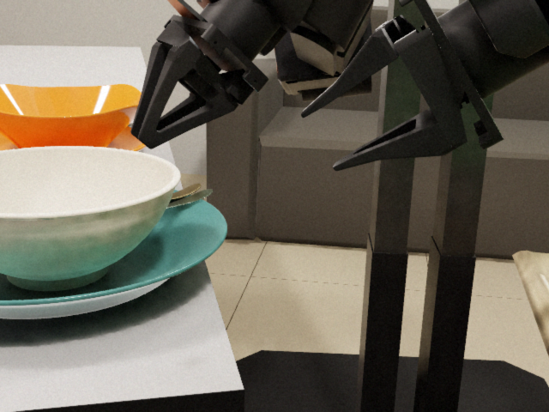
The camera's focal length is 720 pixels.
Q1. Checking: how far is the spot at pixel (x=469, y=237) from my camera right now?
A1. It's roughly 38.7 in from the lens.

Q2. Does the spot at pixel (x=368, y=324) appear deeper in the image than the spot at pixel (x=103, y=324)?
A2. Yep

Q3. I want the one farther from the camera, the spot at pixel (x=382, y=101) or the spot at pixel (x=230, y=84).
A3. The spot at pixel (x=382, y=101) is farther.

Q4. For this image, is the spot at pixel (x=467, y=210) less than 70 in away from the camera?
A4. Yep

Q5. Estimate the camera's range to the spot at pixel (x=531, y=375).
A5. Somewhere near 53.6 in.

